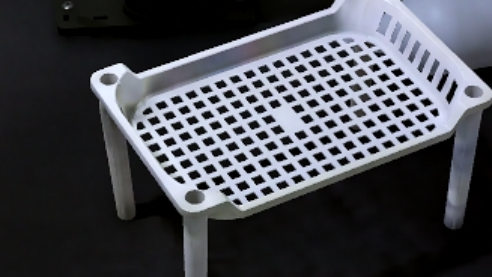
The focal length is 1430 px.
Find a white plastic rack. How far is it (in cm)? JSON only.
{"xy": [346, 17], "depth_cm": 124.1}
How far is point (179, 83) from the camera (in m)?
1.202
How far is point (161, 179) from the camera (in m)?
1.069
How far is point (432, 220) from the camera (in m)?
1.240
